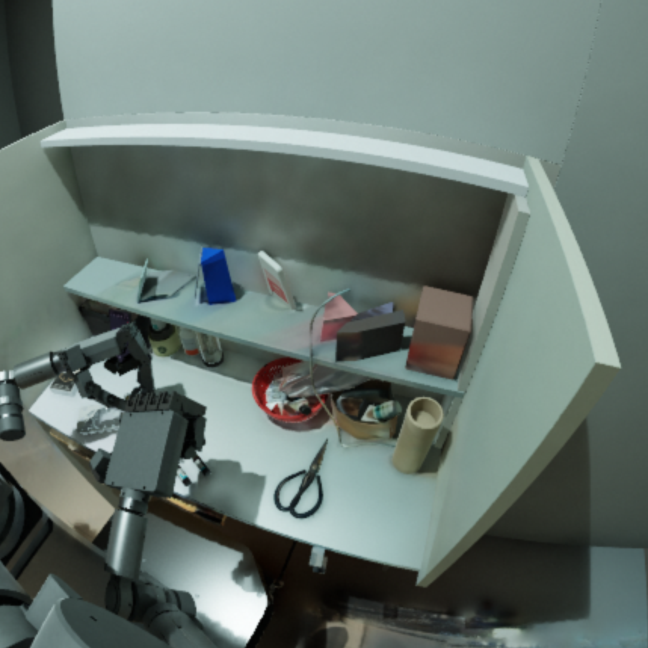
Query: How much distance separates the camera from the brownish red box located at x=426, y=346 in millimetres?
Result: 674 millimetres.
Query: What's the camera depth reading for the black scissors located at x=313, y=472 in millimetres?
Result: 775 millimetres.
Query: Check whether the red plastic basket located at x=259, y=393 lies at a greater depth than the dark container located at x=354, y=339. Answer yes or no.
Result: Yes.
